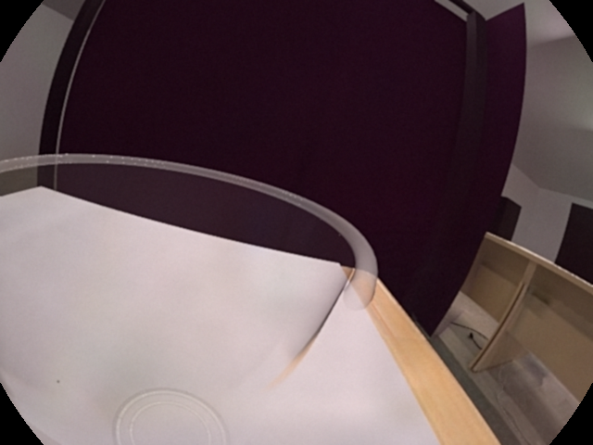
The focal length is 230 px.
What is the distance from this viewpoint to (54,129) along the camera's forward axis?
0.78 m

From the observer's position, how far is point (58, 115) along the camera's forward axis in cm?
78.2

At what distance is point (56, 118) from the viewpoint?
0.77m

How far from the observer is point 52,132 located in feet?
2.54
